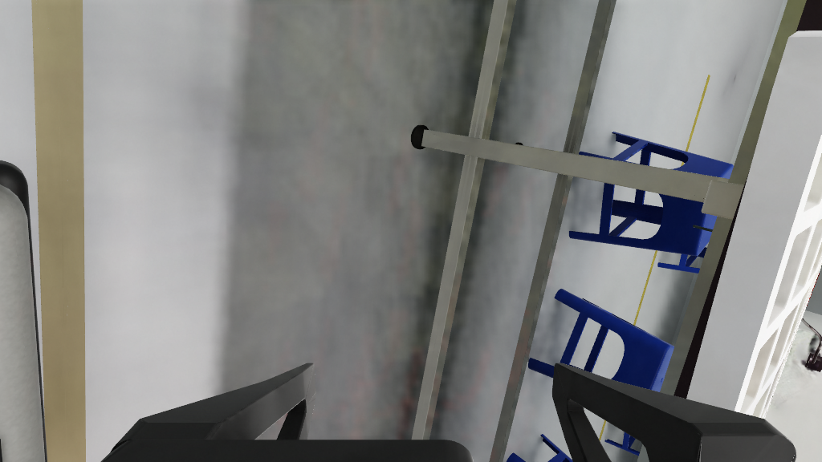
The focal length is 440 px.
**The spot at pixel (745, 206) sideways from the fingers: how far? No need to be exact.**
Right: 6in.

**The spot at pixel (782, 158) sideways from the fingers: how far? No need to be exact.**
Right: 6in.

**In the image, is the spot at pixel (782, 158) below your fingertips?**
No.

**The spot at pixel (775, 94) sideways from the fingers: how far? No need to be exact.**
Right: 6in.

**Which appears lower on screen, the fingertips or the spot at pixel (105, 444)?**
The spot at pixel (105, 444).

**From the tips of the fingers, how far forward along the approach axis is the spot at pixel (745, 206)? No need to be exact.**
2in.

